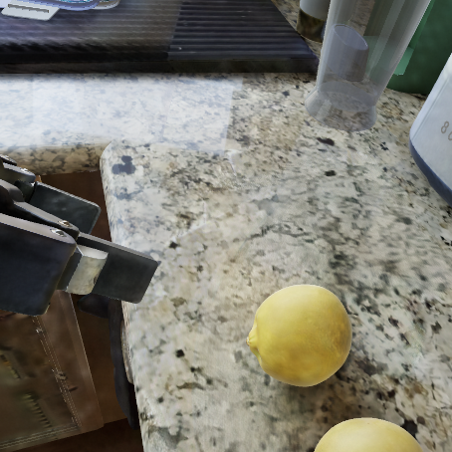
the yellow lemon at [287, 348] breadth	6.2 cm
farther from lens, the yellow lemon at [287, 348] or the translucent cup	The translucent cup
